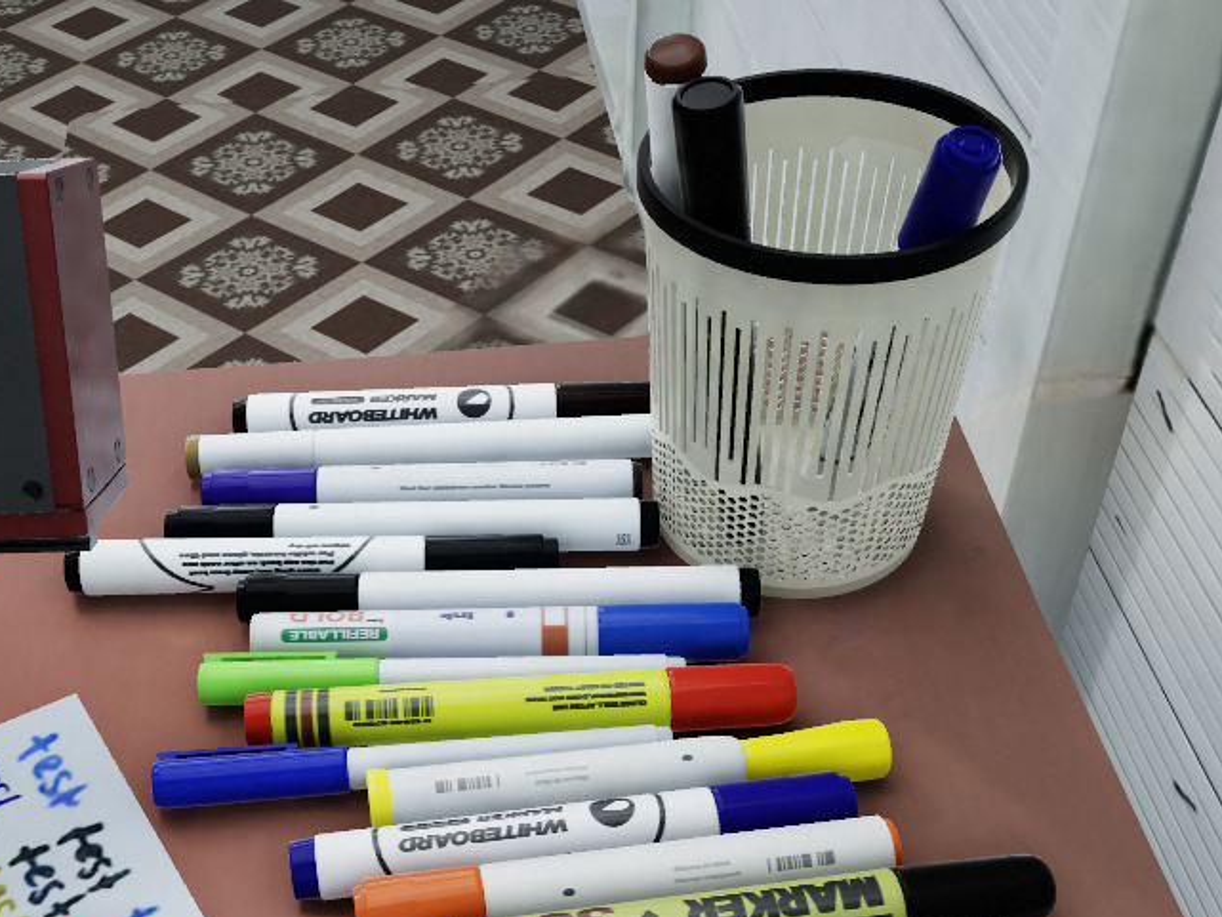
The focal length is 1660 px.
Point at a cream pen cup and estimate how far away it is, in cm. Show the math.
Pixel: (824, 119)
Opposite edges: (833, 68), (833, 596)
Span in pixels = 596 - 68 = 528 px
True span ≈ 14.8 cm
Depth = focal length × true span / span in pixels = 1660 × 14.8 / 528 = 46.5 cm
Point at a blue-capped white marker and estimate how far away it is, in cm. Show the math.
Pixel: (281, 631)
Opposite edges: (250, 631), (749, 631)
Span in pixels = 749 - 250 = 499 px
True span ≈ 13.8 cm
Depth = focal length × true span / span in pixels = 1660 × 13.8 / 499 = 45.9 cm
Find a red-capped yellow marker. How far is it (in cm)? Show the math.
Pixel: (689, 700)
Opposite edges: (244, 725), (796, 691)
Span in pixels = √((796 - 244)² + (725 - 691)²) = 553 px
True span ≈ 14.6 cm
Depth = focal length × true span / span in pixels = 1660 × 14.6 / 553 = 43.8 cm
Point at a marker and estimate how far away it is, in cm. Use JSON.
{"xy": [956, 203], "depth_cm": 39.3}
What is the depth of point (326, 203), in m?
2.23
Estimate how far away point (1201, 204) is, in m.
0.79
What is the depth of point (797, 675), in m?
0.46
